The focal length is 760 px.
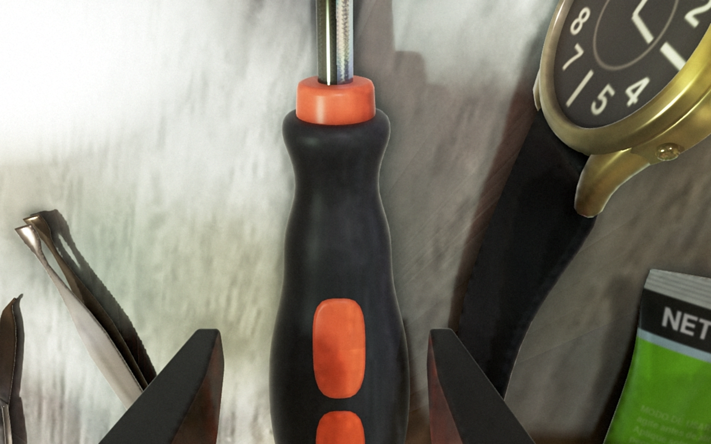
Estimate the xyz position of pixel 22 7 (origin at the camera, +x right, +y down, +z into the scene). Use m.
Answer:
(-0.064, -0.041, 0.147)

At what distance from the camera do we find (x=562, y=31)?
5.54 inches

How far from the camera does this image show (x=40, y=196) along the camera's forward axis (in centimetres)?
16.5

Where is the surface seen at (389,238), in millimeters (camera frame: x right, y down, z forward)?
(7, 3, 155)

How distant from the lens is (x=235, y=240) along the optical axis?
169 mm

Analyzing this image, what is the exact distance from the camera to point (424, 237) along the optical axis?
0.17 metres

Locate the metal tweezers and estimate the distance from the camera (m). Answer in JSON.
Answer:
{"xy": [91, 312], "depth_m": 0.176}

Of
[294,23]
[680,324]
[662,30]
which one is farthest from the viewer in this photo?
[680,324]

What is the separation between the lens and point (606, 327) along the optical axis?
179 millimetres

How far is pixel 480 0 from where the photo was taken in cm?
14.5

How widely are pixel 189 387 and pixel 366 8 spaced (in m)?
0.08

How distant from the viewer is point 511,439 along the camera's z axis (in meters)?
0.11

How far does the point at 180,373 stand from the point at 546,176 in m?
0.07

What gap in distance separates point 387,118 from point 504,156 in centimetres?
2.9

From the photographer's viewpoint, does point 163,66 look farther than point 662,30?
Yes

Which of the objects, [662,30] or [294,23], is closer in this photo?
[662,30]

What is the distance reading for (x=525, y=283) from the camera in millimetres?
145

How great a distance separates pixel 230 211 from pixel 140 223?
2.0cm
